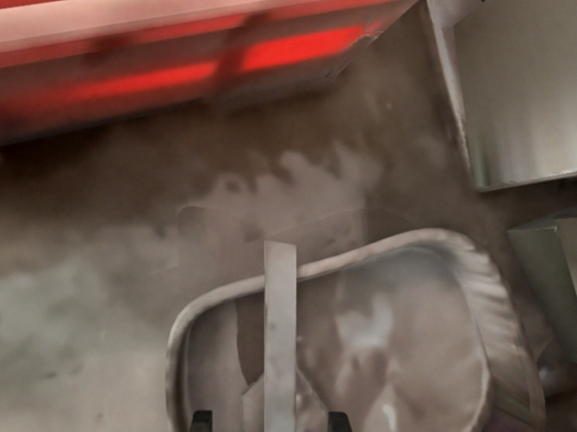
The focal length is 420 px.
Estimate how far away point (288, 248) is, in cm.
22.6
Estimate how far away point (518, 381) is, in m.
0.254
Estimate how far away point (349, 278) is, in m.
0.260
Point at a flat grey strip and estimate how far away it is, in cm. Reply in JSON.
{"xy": [282, 416], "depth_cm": 21.2}
